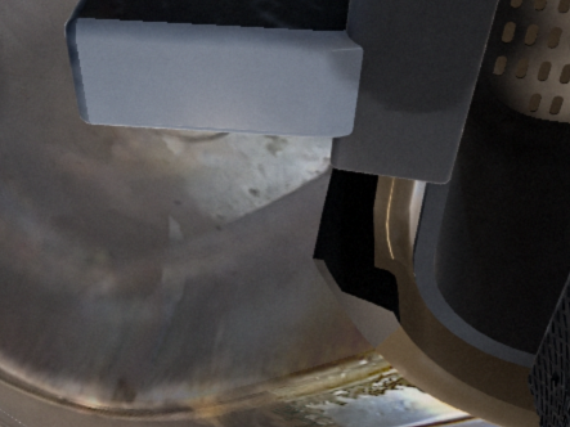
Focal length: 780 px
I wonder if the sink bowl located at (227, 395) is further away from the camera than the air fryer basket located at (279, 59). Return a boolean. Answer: True
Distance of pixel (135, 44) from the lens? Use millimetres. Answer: 149 mm
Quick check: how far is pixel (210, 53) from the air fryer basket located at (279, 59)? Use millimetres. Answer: 14 mm
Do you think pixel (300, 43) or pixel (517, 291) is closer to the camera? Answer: Pixel (300, 43)
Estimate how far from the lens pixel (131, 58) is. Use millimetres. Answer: 152 mm
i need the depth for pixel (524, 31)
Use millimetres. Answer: 266 mm
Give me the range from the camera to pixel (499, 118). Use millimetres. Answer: 293 mm
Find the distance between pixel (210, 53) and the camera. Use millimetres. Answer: 150 mm
